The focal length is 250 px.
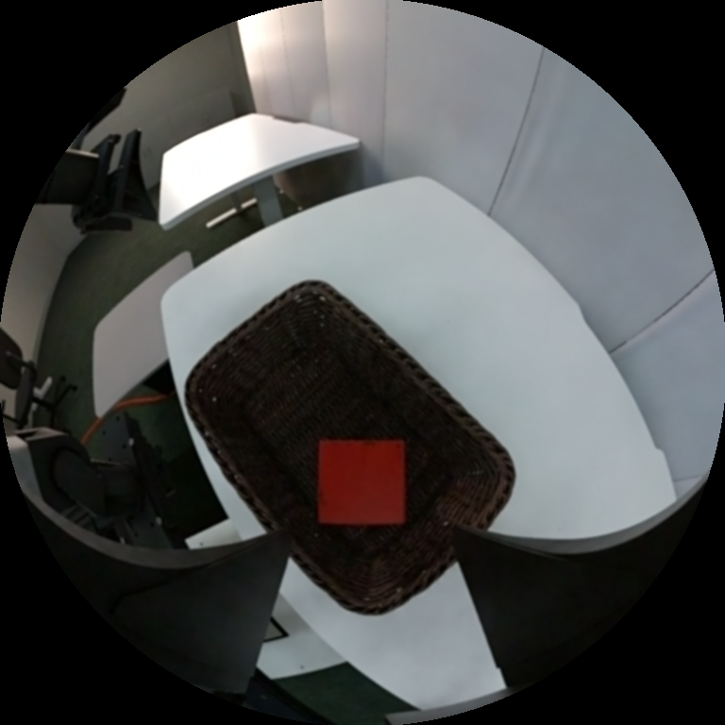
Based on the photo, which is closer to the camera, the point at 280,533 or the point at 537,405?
the point at 280,533

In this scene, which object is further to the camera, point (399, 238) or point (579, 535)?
point (399, 238)

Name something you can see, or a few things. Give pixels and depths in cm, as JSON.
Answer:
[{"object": "dark brown wicker basket", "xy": [298, 405], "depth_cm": 25.2}, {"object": "red cube", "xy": [361, 474], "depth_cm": 13.4}]

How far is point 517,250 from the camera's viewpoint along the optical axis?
16.39 inches

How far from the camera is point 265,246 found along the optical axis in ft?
1.351

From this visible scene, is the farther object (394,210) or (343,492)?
(394,210)

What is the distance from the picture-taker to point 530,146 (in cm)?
25.7

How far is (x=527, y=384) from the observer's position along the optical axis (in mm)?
309

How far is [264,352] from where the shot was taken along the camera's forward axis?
0.847ft

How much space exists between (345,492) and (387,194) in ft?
1.878

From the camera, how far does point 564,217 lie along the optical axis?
29.6 centimetres

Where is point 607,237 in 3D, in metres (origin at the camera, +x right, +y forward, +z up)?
(0.411, 0.238, 0.210)

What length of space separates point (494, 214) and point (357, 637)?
2.582ft

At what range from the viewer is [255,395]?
0.263 meters

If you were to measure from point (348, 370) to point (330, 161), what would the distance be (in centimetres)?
113.8

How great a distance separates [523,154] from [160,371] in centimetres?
144.6

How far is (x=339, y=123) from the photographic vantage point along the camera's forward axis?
0.653m

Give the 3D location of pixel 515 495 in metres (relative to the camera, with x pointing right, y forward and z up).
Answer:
(0.199, 0.252, -0.172)
